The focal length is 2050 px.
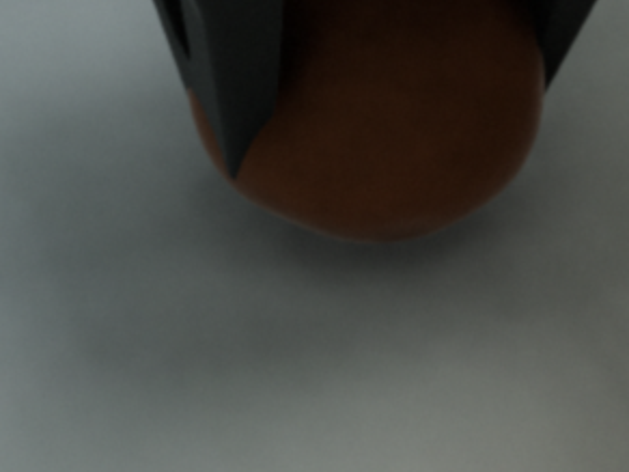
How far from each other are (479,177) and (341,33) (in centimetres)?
2.3

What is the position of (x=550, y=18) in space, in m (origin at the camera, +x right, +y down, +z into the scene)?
(0.026, -0.024, 0.223)

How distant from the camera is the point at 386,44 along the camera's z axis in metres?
0.22

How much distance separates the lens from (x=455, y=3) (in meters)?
0.22

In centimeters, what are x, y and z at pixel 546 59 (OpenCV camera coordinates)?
(2.6, -2.0, 23.0)

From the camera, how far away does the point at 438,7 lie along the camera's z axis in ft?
0.71

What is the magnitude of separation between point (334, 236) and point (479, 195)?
0.056 ft

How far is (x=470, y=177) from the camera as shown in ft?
0.73

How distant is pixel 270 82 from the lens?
0.21 metres

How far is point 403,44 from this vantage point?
216 mm

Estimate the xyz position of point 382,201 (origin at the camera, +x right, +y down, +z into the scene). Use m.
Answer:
(0.007, -0.004, 0.222)

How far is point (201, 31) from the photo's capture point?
0.676 feet

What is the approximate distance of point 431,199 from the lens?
223 mm

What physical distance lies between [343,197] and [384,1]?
0.071 feet

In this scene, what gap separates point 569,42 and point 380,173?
0.03m

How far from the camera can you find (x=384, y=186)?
0.22 metres
